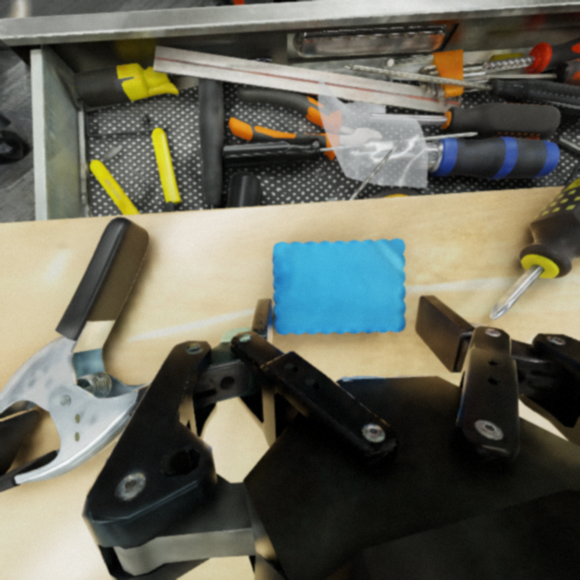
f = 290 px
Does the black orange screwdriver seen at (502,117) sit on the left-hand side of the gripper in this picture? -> no
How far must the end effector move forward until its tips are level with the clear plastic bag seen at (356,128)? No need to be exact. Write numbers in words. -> sixteen centimetres
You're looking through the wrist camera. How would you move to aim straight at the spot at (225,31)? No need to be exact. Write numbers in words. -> eight centimetres to the left, nineteen centimetres up
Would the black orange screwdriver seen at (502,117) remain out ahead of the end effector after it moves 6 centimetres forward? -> yes
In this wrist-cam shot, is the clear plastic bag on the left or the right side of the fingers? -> right
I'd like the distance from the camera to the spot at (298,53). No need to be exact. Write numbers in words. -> twenty-nine centimetres
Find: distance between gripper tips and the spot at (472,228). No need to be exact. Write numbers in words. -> nine centimetres
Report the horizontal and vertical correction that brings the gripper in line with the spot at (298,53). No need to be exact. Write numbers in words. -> two centimetres to the left, eighteen centimetres up
